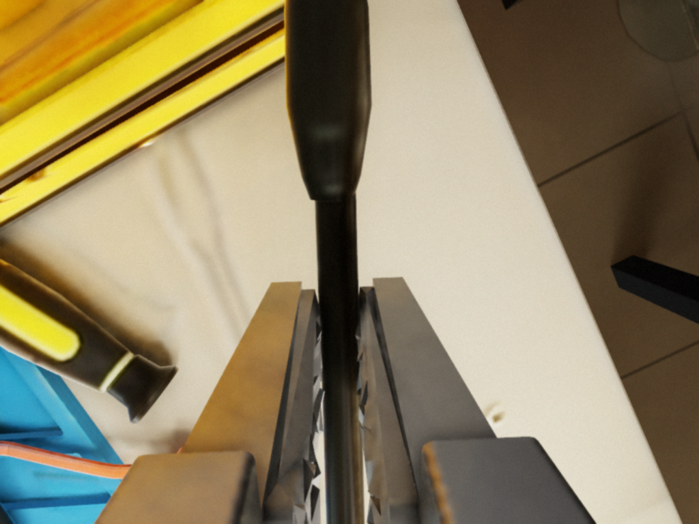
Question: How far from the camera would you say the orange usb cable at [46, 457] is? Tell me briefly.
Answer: Maybe 132 mm.

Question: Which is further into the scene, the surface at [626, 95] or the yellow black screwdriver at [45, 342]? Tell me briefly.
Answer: The surface at [626, 95] is the farther one.

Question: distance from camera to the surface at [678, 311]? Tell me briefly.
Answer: Around 757 mm.

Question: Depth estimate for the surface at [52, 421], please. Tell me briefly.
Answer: Estimated at 138 mm.

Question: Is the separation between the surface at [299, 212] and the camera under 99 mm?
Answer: No.

